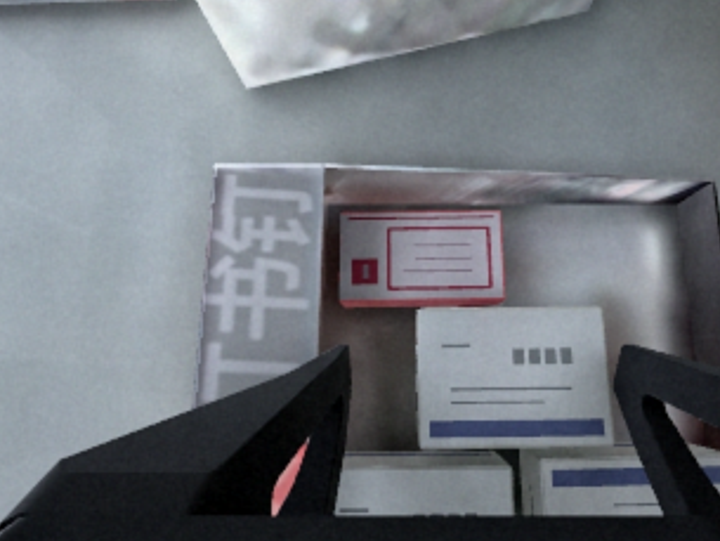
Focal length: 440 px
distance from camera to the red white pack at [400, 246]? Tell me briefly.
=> I'd say 0.144m.
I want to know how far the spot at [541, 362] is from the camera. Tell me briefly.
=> Looks like 0.119m.
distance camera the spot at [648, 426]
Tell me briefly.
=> It's about 0.097m away.
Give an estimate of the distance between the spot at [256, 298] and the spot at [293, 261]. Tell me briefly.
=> That's roughly 0.015m.
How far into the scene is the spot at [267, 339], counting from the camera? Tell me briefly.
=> Close to 0.126m.
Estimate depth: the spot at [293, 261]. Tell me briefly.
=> It's about 0.130m away.
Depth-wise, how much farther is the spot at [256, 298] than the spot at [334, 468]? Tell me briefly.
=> Roughly 0.030m.
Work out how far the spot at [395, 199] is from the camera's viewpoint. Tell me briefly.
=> I'd estimate 0.157m.
